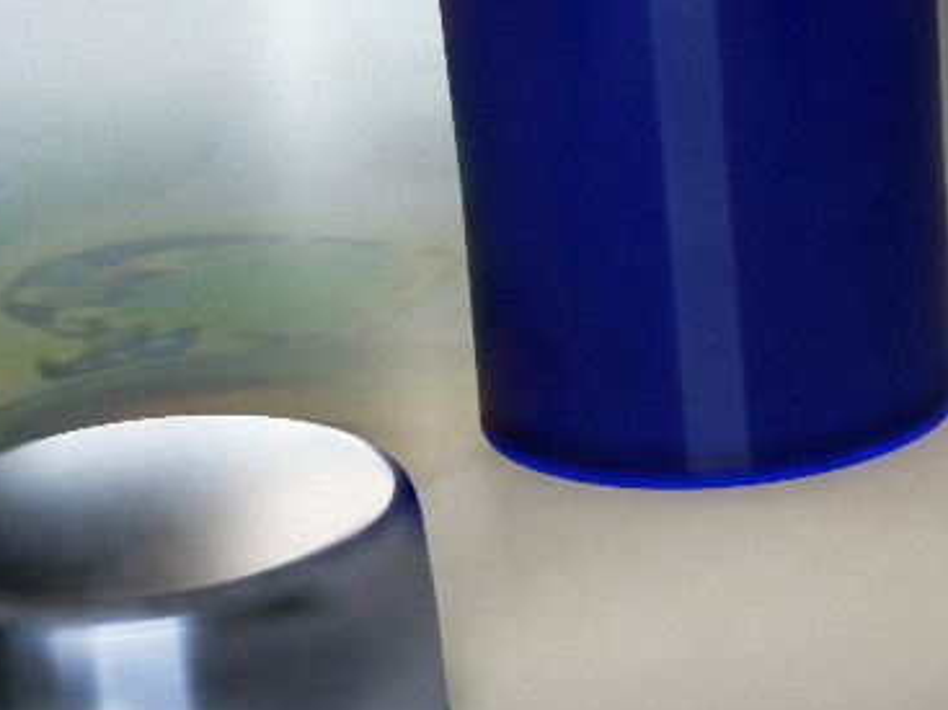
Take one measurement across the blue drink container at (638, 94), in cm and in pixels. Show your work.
Physical span ≈ 6.8 cm
Endpoints: (452, 104), (939, 78)
Span in the image = √((939 − 452)² + (104 − 78)²) = 488 px
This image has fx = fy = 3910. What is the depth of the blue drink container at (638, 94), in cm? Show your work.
Depth = focal length × physical span / span in the image = 3910 × 6.8 / 488 = 54.5 cm
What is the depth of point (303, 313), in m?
0.647
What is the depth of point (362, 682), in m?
0.458
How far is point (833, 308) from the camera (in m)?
0.544
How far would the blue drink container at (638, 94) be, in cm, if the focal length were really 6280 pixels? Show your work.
Depth = focal length × physical span / span in the image = 6280 × 6.8 / 488 = 87.5 cm
